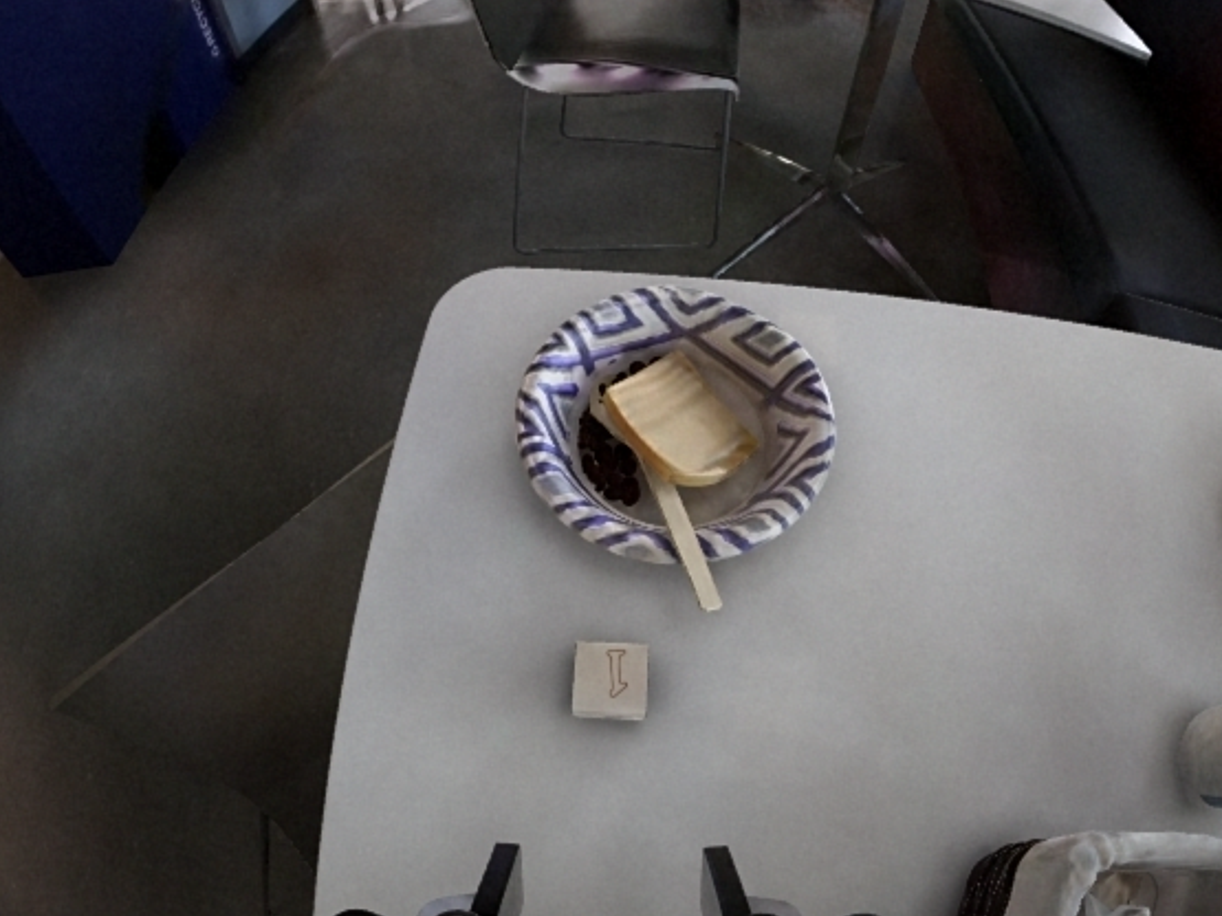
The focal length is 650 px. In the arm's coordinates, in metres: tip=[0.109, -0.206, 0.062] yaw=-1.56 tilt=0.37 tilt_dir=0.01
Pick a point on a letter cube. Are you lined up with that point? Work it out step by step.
Letter cube: at (595, 692)
Where the gripper would land: (616, 829)
Error right in the picture ≈ -0.008 m
Error up in the picture ≈ 0.060 m
Picture right, in the arm's axes = (cos(yaw), sin(yaw)) = (cos(-1.56), sin(-1.56)) = (0.011, -1.000)
Picture up, in the arm's axes = (-sin(yaw), cos(yaw)) = (1.000, 0.011)
Move = error right × picture right + error up × picture up = -0.008 × (0.011, -1.000) + 0.060 × (1.000, 0.011) = (0.060, 0.009) m
New position = tip + move = (0.109, -0.206) + (0.060, 0.009) = (0.169, -0.197) m
Length of the move = √(0.060² + 0.009²) = 0.061 m
Lined up (within 0.02 m)? 0.061 ≥ 0.02, so no
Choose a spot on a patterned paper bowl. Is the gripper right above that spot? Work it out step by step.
Patterned paper bowl: at (628, 333)
Where the gripper would land: (616, 829)
Error right in the picture ≈ 0.006 m
Error up in the picture ≈ 0.243 m
Picture right, in the arm's axes = (cos(yaw), sin(yaw)) = (cos(-1.56), sin(-1.56)) = (0.011, -1.000)
Picture up, in the arm's axes = (-sin(yaw), cos(yaw)) = (1.000, 0.011)
Move = error right × picture right + error up × picture up = 0.006 × (0.011, -1.000) + 0.243 × (1.000, 0.011) = (0.243, -0.003) m
New position = tip + move = (0.109, -0.206) + (0.243, -0.003) = (0.352, -0.209) m
Length of the move = √(0.243² + (-0.003)²) = 0.243 m
Lined up (within 0.02 m)? 0.243 ≥ 0.02, so no
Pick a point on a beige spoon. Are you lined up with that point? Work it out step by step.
Beige spoon: at (688, 555)
Where the gripper would land: (616, 829)
Error right in the picture ≈ 0.029 m
Error up in the picture ≈ 0.115 m
Picture right, in the arm's axes = (cos(yaw), sin(yaw)) = (cos(-1.56), sin(-1.56)) = (0.011, -1.000)
Picture up, in the arm's axes = (-sin(yaw), cos(yaw)) = (1.000, 0.011)
Move = error right × picture right + error up × picture up = 0.029 × (0.011, -1.000) + 0.115 × (1.000, 0.011) = (0.115, -0.028) m
New position = tip + move = (0.109, -0.206) + (0.115, -0.028) = (0.224, -0.234) m
Length of the move = √(0.115² + (-0.028)²) = 0.118 m
Lined up (within 0.02 m)? 0.118 ≥ 0.02, so no
